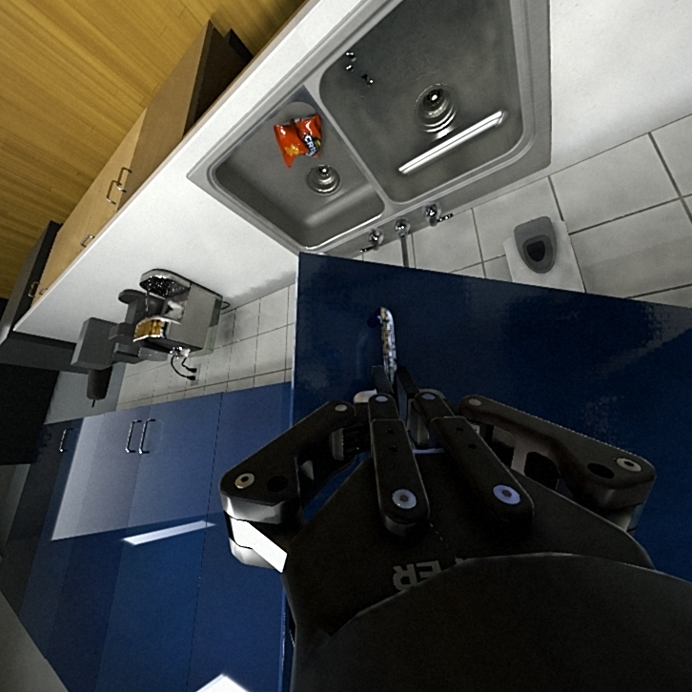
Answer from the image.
Along the optical axis, what's the offset from the cupboard door seen at (137, 673) to the coffee machine seen at (183, 313) in centimetres? approx. 52.3 cm
Let me know the depth of the wall-mounted dispenser seen at (537, 237). Measure in centimetres. approx. 67.9 cm
How far does pixel (284, 82) lie from the point of view of this shot in centimetres? approx. 58.2 cm
Measure the cupboard door seen at (137, 673) to the low cabinet door seen at (84, 227), straight line. Measure in centimetres. approx. 180.3 cm
how far apart the coffee machine seen at (183, 313) and the wall-mounted dispenser seen at (537, 237)
Measure in centimetres. approx. 127.7 cm
